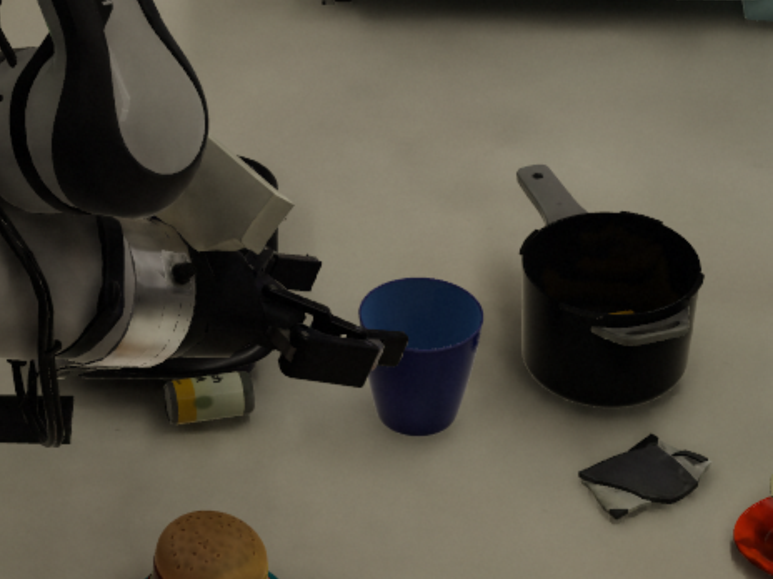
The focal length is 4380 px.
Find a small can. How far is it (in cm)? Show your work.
Pixel: (182, 406)
Opposite edges: (165, 404), (253, 391)
Apparent size = sqrt((253 - 165)^2 + (404 - 391)^2) = 89 px
True size ≈ 5.6 cm
Distance = focal length * true size / apparent size = 4380 * 5.6 / 89 = 275.6 cm
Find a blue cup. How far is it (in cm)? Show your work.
Pixel: (437, 396)
Opposite edges: (420, 278), (420, 437)
Apparent size = 437 - 278 = 159 px
True size ≈ 10.1 cm
Distance = focal length * true size / apparent size = 4380 * 10.1 / 159 = 278.2 cm
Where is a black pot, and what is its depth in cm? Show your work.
Pixel: (622, 356)
Opposite edges: (521, 287), (702, 282)
Apparent size = sqrt((702 - 521)^2 + (287 - 282)^2) = 181 px
True size ≈ 11.4 cm
Distance = focal length * true size / apparent size = 4380 * 11.4 / 181 = 275.9 cm
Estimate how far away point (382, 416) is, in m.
2.76
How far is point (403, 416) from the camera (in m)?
2.75
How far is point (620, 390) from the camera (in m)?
2.77
